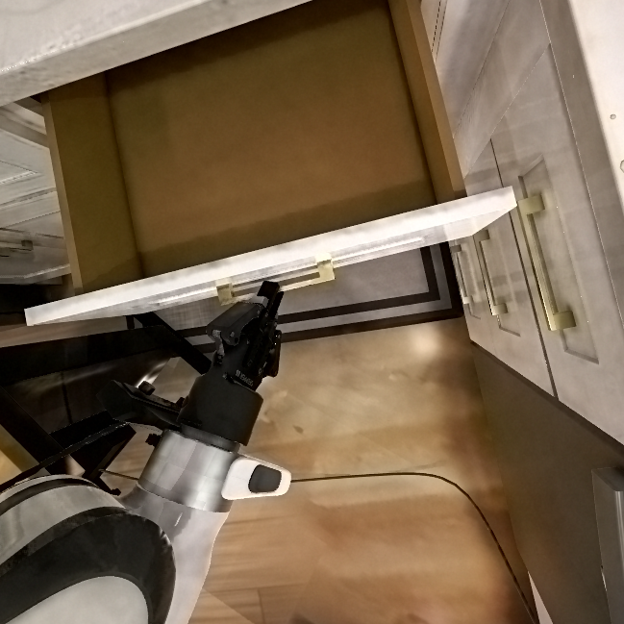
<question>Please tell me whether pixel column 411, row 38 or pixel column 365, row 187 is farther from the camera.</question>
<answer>pixel column 365, row 187</answer>
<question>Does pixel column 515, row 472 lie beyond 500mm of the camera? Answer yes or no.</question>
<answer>Yes</answer>
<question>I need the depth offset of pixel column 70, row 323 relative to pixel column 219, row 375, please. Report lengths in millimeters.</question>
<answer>1102</answer>
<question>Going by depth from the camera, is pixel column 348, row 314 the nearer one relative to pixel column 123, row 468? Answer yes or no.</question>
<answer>Yes</answer>
